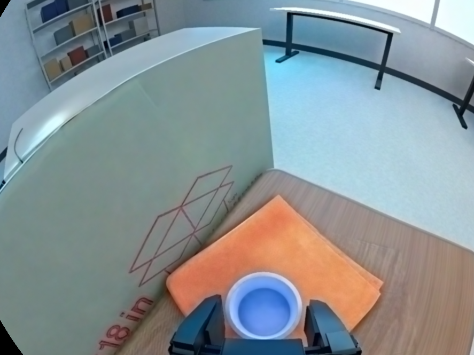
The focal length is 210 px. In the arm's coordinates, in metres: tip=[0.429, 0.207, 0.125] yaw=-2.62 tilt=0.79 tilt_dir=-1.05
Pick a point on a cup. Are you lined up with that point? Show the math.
Cup: at (258, 297)
Going straight down, the gripper lands at: (265, 315)
Gap right in the image: about -0.004 m
Gap up in the image: about 0.016 m
Image right, in the arm's axes = (cos(yaw), sin(yaw)) = (cos(-2.62), sin(-2.62)) = (-0.867, -0.498)
Image up, in the arm's axes = (-sin(yaw), cos(yaw)) = (0.498, -0.867)
Move = gap right * image right + gap up * image up = -0.004 * (-0.867, -0.498) + 0.016 * (0.498, -0.867) = (0.011, -0.012) m
New position = tip + move = (0.429, 0.207) + (0.011, -0.012) = (0.440, 0.195) m
Distance to move = sqrt(0.011^2 + (-0.012)^2) = 0.016 m
Lined up (within 0.02 m)? 0.016 < 0.02, so yes
